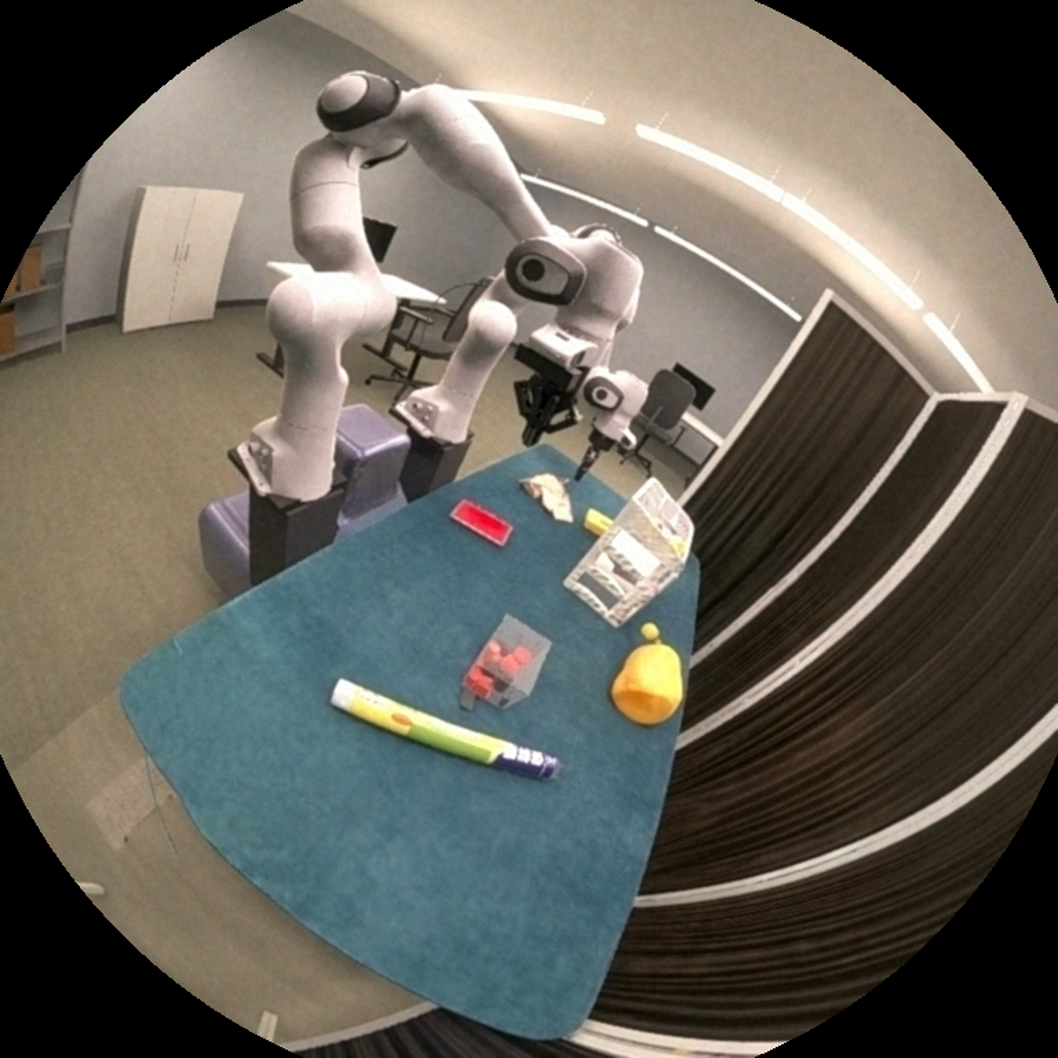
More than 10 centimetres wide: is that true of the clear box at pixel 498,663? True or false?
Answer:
False
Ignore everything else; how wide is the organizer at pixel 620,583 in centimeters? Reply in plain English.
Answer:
I'd estimate 16.5 centimetres.
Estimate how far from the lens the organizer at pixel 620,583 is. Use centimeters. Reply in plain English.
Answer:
Maybe 78.2 centimetres.
